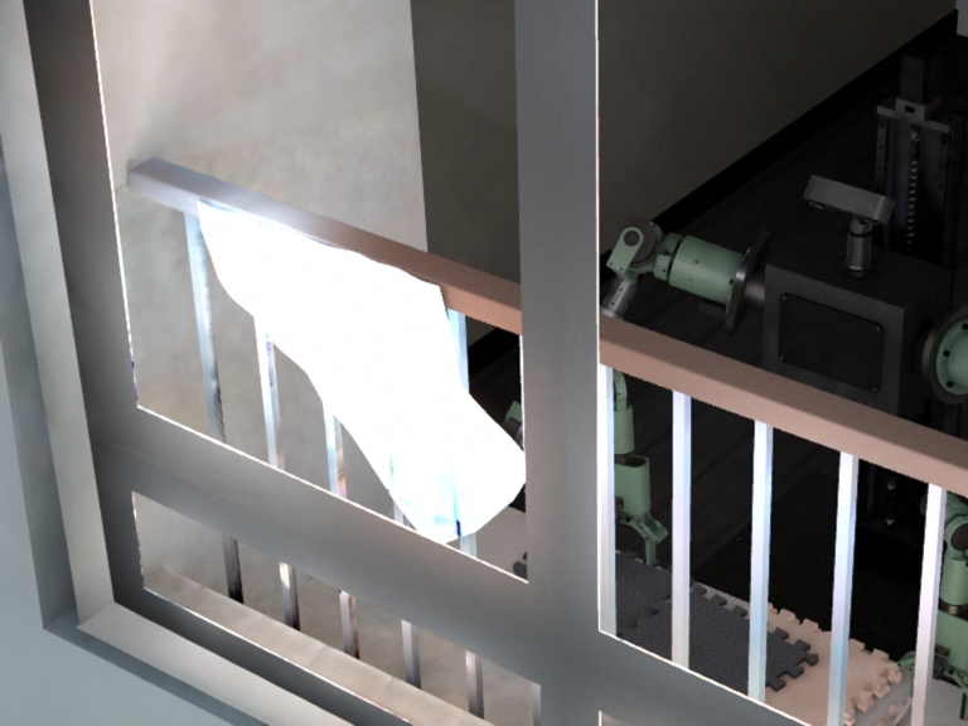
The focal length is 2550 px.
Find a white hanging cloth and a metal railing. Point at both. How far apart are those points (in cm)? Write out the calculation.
White hanging cloth: pixel (361, 374), depth ≈ 371.0 cm
Metal railing: pixel (726, 387), depth ≈ 327.1 cm
Gap across the image ≈ 49.1 cm
Depth gap = 371.0 - 327.1 = 43.9 cm
Straight-line distance = √(gap across the image² + depth gap²) = √(49.1² + 43.9²) = 65.9 cm
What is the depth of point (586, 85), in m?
2.97
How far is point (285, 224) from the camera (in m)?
3.67
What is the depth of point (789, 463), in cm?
576.6
